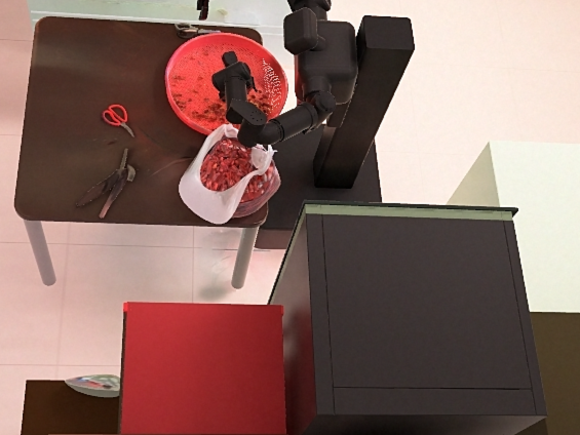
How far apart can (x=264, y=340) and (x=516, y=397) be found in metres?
0.680

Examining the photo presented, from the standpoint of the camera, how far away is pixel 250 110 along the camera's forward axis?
2.738 metres

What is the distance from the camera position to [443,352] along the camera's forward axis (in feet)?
6.523

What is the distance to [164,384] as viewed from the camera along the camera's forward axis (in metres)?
2.151

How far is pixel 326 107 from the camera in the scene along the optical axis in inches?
113.76

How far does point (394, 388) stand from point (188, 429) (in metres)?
0.559

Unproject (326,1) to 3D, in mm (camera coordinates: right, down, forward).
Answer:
(139, -813, 3114)

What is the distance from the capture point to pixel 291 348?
7.440 ft

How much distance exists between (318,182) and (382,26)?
970 millimetres

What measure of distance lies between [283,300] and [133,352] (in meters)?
0.488

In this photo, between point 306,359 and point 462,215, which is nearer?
point 306,359

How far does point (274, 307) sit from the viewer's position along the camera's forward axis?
2298 millimetres

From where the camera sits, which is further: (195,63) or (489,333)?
(195,63)

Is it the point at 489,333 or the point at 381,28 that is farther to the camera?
the point at 381,28

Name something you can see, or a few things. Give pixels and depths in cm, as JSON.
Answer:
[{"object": "glass display cabinet", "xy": [373, 376], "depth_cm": 193.4}, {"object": "red perforated tray", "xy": [268, 58], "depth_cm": 352.3}]

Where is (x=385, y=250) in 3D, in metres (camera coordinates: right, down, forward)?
(0.242, 0.085, 2.091)

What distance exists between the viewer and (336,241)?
208.2 centimetres

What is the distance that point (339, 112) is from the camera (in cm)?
322.7
